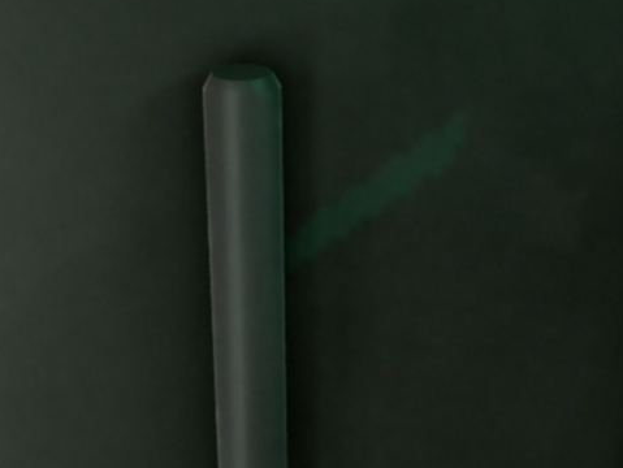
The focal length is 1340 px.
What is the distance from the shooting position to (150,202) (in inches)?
6.56

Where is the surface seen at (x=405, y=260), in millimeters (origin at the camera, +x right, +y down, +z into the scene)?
(12, 3, 172)

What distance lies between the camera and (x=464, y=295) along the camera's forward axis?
17.5cm

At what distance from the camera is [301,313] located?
174 millimetres

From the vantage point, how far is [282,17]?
15.9 cm

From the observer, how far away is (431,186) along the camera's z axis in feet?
0.55

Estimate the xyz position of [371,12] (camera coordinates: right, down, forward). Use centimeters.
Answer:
(0.7, -2.6, 15.9)

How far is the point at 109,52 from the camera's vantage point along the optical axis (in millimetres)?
159

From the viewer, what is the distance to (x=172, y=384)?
0.580ft

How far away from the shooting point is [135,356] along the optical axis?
0.17 m

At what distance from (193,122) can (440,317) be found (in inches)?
1.64

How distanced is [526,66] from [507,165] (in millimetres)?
13

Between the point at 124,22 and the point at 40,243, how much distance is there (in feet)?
0.10

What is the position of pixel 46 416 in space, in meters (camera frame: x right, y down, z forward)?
(-0.036, 0.025, 0.177)

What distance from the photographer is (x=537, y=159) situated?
168 millimetres
